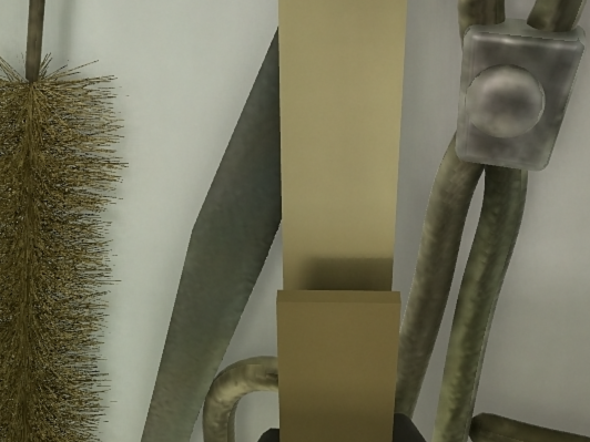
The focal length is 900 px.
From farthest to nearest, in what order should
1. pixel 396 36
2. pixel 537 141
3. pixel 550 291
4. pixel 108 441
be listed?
1. pixel 108 441
2. pixel 550 291
3. pixel 537 141
4. pixel 396 36

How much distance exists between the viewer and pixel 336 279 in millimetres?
96

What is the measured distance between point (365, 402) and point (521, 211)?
3.5 cm

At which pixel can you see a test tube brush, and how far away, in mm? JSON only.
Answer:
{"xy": [30, 430], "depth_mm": 145}

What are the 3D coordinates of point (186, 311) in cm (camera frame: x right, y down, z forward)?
(-1.5, 1.3, 13.0)

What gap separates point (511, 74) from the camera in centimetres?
9.8

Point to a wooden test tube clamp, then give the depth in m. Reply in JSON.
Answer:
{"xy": [342, 51], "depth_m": 0.083}

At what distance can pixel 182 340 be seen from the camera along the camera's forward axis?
0.134 metres

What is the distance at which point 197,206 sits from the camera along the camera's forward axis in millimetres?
131

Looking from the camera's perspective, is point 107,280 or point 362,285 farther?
point 107,280

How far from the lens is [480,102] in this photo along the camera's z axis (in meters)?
0.100

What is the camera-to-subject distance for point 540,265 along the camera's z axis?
12.2 cm

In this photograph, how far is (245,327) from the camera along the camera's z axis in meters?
0.139

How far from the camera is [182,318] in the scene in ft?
0.430

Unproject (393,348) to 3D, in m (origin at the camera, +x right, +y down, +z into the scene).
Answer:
(0.009, 0.012, 0.087)

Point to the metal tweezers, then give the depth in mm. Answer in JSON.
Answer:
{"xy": [204, 299], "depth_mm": 127}

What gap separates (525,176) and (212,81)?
4.3 cm

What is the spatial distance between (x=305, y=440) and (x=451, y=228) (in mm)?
35

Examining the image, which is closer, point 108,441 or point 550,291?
point 550,291
